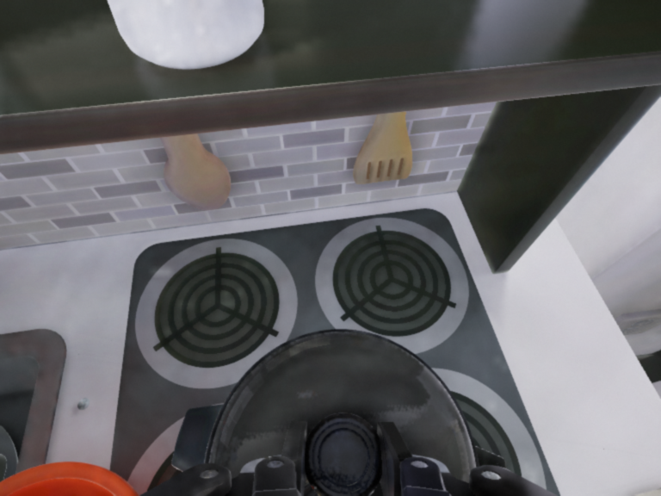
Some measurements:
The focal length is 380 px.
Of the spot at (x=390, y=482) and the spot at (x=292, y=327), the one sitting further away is the spot at (x=292, y=327).
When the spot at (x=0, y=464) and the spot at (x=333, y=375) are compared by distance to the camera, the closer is the spot at (x=333, y=375).
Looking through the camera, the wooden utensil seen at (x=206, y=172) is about 10 inches away.
